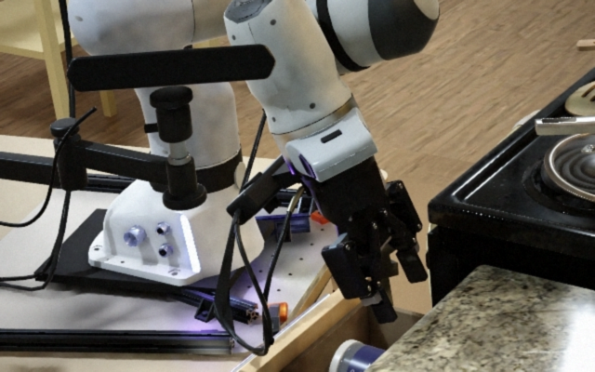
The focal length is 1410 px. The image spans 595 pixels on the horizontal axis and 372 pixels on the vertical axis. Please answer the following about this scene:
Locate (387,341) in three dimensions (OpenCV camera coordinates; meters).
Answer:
(0.103, 0.178, 1.618)

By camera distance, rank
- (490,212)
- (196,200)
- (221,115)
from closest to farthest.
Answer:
(196,200) < (490,212) < (221,115)

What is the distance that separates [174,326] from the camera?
1685 millimetres

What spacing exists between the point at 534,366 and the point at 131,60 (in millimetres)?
494

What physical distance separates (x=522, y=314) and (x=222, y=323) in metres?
0.308

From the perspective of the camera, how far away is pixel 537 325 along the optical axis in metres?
1.412

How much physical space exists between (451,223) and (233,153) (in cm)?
31.1

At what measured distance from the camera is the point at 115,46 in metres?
1.592

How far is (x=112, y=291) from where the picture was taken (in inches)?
69.85

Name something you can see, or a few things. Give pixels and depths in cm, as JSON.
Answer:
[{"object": "saucepan", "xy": [566, 127], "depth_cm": 143.0}]

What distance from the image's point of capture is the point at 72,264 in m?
1.798

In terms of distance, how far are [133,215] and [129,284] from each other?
0.085 meters

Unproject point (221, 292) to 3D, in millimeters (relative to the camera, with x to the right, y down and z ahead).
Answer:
(-79, 111, 1477)

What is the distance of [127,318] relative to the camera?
5.615 feet

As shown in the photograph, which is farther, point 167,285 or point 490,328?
point 167,285

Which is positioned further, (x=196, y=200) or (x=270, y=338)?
(x=270, y=338)

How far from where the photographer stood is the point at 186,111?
3.865 ft

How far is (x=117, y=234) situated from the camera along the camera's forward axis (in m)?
1.769
